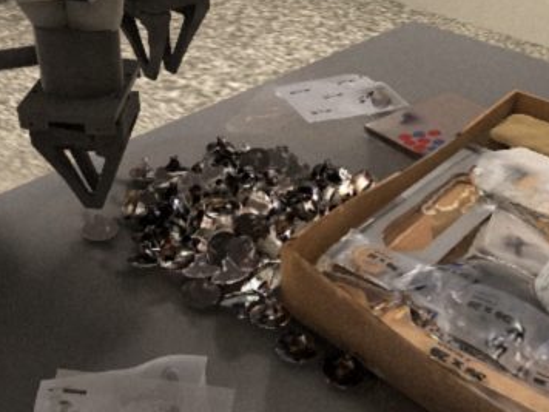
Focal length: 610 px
What's the camera's distance to the knob at (96, 224), in cm?
=> 51.3
Nearer to camera: pixel (114, 11), or pixel (127, 158)?
=> pixel (114, 11)
Estimate the camera's range to the clear plastic packaging at (508, 301). Give it in cm.
=> 39.9
does pixel (321, 151) exceed 31 centimetres in distance from the camera
Yes or no?
=> Yes
Please tell me whether pixel (446, 227) or pixel (50, 25) is farther from the camera.
=> pixel (446, 227)
